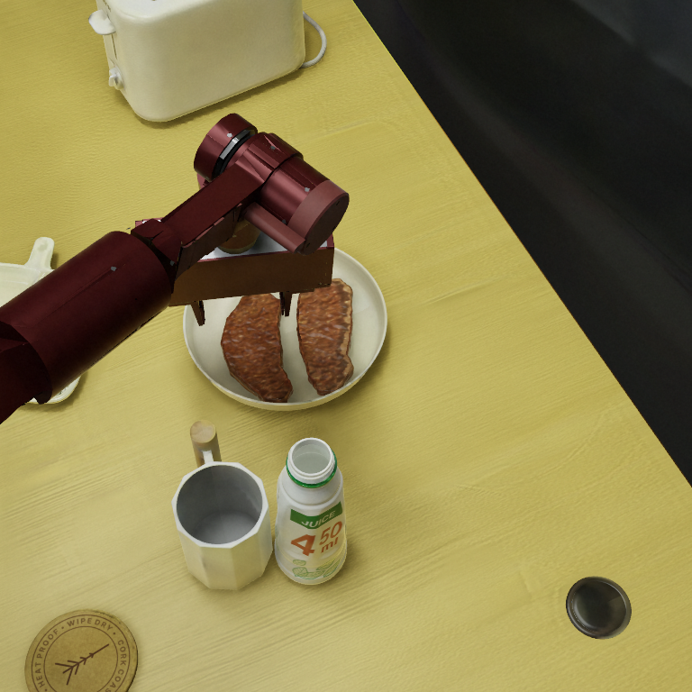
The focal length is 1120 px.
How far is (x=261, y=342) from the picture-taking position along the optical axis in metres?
1.157

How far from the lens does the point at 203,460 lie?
103.0 centimetres

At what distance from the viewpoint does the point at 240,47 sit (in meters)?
1.302

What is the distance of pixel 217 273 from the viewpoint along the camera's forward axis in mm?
945

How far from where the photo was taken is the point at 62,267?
66.9 cm

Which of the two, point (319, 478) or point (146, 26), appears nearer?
point (319, 478)

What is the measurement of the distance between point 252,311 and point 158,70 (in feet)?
1.013

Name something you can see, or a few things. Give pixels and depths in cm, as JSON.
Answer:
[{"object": "white mug", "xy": [216, 541], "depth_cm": 105.2}, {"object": "white juice bottle", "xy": [319, 476], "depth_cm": 88.2}]

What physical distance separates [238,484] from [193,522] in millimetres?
65

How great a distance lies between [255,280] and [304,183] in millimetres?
219

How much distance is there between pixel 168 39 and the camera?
1238 mm

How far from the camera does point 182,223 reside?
28.61 inches

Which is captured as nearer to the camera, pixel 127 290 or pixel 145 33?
pixel 127 290

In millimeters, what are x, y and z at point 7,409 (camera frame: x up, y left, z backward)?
(-35, 188, -626)

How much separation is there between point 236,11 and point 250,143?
544 millimetres

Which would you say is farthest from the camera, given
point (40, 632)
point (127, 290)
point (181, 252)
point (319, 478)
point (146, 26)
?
point (146, 26)

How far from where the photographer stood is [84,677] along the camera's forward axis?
0.982 meters

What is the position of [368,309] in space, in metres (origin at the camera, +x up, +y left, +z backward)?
(0.039, -0.024, -1.196)
